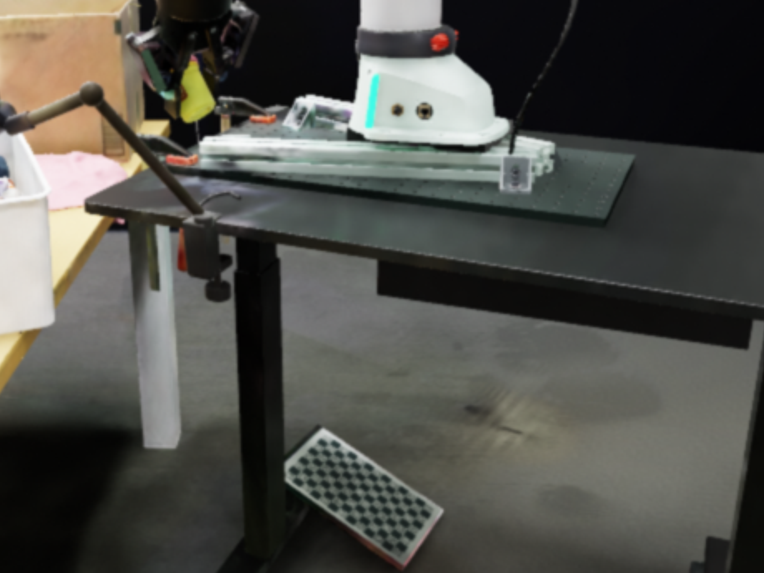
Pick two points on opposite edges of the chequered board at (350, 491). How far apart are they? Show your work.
Physical size ≈ 31.5 cm
Opposite edges: (290, 449), (422, 541)
Apparent size = √((422 − 290)² + (541 − 449)²) = 161 px
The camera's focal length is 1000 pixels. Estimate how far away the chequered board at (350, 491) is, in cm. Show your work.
Depth = focal length × physical size ÷ apparent size = 1000 × 31.5 ÷ 161 = 195.7 cm
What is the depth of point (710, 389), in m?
2.50
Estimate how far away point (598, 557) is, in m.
1.90
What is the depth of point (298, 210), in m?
1.28
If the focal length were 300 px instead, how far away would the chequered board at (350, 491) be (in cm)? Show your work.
Depth = focal length × physical size ÷ apparent size = 300 × 31.5 ÷ 161 = 58.7 cm
